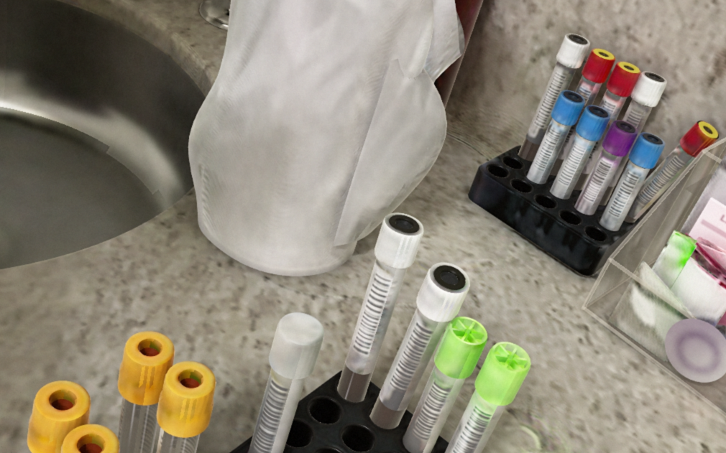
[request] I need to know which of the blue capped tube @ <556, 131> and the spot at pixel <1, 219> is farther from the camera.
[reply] spot at pixel <1, 219>
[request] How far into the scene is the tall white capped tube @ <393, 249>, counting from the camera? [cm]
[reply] 32.8
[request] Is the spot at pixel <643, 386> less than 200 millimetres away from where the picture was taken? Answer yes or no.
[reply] no
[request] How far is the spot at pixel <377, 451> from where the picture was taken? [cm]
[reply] 35.2
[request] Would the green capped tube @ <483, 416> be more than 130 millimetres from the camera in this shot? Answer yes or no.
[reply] yes
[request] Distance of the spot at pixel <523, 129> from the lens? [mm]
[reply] 604
